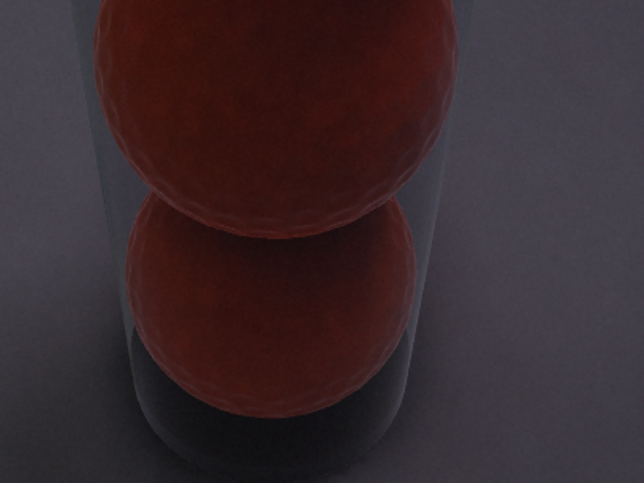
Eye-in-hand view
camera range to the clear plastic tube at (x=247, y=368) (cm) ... 14.1
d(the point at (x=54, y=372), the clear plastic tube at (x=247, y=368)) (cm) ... 5.0
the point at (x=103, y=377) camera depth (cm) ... 17.7
